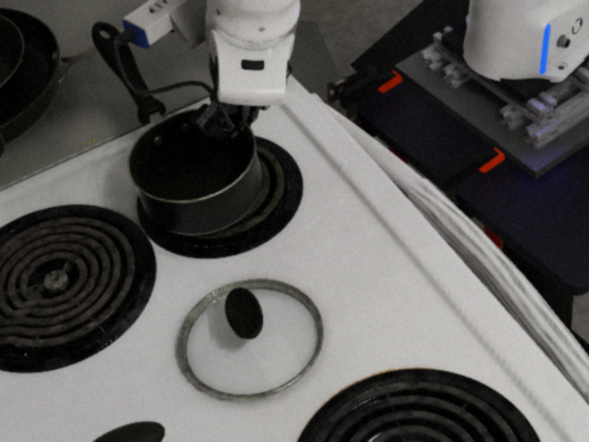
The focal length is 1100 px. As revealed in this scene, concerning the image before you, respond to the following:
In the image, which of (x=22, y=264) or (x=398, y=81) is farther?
(x=398, y=81)

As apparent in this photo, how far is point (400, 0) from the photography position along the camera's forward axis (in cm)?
290.2

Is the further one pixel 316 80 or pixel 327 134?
pixel 316 80

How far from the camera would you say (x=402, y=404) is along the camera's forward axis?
106.4 centimetres

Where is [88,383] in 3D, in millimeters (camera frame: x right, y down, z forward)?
(-207, 164, 1109)

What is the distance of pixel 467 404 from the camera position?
3.429ft

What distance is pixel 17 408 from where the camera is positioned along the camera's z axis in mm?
1101

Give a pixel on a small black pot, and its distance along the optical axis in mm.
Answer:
[179,181], 1245 mm

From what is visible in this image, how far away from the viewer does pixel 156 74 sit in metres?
1.408

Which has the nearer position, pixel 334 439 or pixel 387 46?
pixel 334 439

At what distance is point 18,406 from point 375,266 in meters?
0.390

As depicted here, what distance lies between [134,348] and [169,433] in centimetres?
11.2

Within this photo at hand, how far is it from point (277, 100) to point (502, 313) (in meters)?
0.309

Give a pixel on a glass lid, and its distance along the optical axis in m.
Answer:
(227, 351), 1.085 m

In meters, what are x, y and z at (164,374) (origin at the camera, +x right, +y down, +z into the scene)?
(-0.131, 0.153, 1.105)

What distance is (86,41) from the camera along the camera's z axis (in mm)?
1472

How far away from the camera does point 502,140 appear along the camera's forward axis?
1499mm

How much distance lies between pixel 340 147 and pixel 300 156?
49mm

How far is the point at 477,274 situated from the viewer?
4.059 ft
